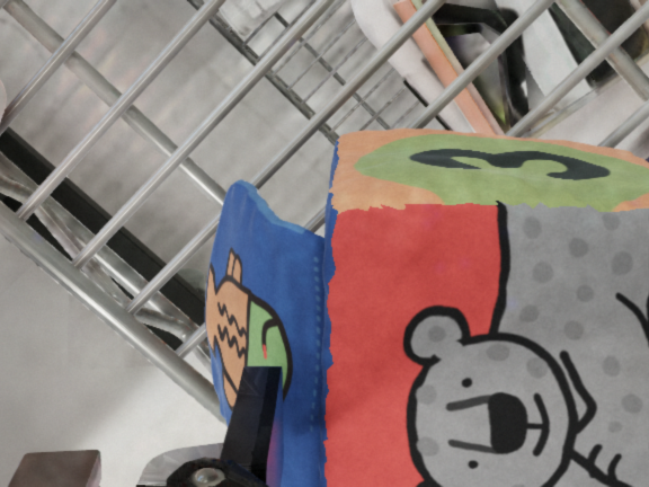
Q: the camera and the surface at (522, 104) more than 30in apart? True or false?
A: False.
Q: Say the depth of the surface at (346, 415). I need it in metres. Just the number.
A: 0.153
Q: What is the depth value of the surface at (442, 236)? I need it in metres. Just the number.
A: 0.140
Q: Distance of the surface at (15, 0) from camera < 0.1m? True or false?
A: False.
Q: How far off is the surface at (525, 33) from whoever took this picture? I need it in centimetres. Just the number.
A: 54.6
